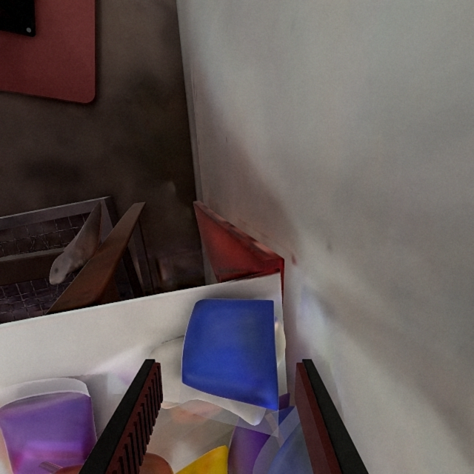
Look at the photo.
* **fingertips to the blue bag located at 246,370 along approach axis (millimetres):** 6
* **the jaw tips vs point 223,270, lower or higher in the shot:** lower
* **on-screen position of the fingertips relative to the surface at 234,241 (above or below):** below
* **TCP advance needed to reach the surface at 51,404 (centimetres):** 0.9
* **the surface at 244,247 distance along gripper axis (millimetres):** 114
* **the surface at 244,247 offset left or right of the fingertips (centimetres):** 1.1 right
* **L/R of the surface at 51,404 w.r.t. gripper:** left
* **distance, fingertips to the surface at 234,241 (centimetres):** 14.9
